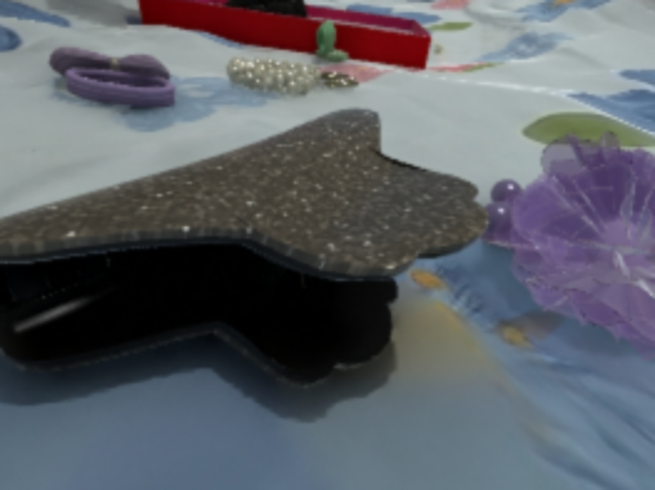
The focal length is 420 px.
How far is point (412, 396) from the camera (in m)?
0.08
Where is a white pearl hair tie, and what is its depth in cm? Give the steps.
Position in the image: (285, 75)
Opposite edges: (226, 69), (351, 86)
Span in pixels = √((351 - 226)² + (86 - 69)²) = 126 px
Physical span ≈ 7.8 cm
Depth = focal length · physical span / span in pixels = 420 · 7.8 / 126 = 26.0 cm
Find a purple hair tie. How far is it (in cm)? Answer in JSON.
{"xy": [633, 232], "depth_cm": 11.2}
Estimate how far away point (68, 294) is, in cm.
7.4
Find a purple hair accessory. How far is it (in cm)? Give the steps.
Position in the image: (90, 75)
Opposite edges: (54, 71), (171, 84)
Span in pixels = √((171 - 54)² + (84 - 71)²) = 118 px
Physical span ≈ 5.7 cm
Depth = focal length · physical span / span in pixels = 420 · 5.7 / 118 = 20.3 cm
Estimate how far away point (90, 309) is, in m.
0.08
